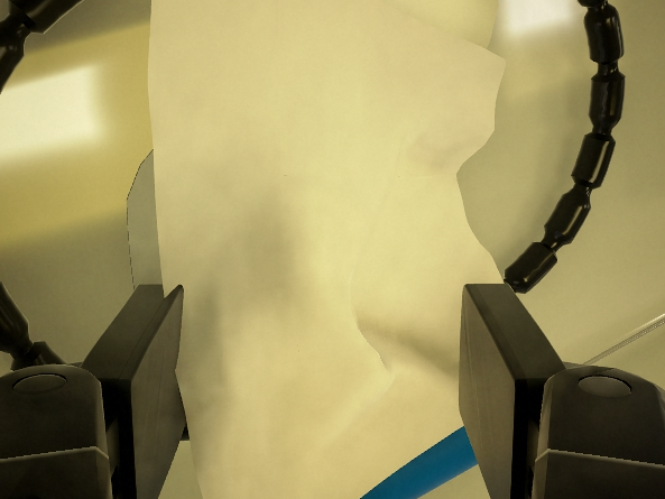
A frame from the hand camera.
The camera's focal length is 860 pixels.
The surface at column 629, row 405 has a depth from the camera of 8.3 cm.
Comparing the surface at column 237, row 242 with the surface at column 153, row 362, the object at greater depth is the surface at column 237, row 242.
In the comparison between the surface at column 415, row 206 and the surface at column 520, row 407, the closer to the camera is the surface at column 520, row 407.
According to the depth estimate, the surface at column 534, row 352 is 10.2 cm from the camera.
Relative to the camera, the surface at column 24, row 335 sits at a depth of 18.0 cm.
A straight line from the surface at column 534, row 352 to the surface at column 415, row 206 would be 11.5 cm long.
